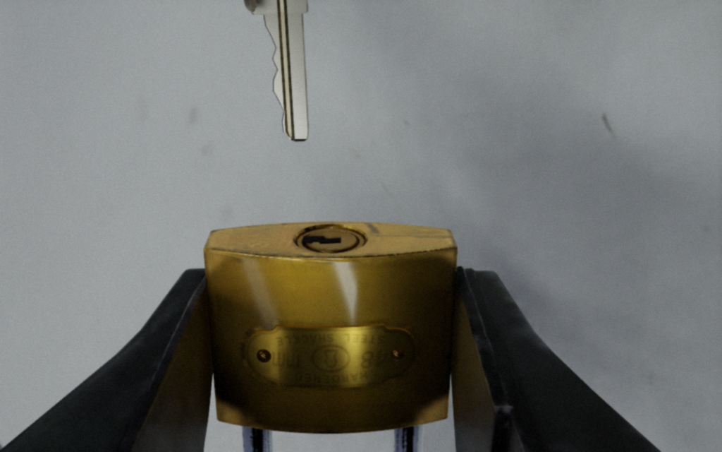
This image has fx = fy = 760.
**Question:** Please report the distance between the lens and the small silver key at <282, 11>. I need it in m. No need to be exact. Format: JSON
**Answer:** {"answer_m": 0.12}

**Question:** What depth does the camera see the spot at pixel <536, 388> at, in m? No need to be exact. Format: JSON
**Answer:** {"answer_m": 0.12}

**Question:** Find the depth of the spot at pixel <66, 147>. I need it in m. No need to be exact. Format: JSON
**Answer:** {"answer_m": 0.39}

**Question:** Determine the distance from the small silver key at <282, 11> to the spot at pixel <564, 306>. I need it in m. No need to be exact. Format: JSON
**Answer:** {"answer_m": 0.19}

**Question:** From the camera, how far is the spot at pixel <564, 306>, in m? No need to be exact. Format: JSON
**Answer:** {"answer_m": 0.28}

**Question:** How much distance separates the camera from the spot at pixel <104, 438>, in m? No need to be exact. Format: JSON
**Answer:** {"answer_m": 0.11}

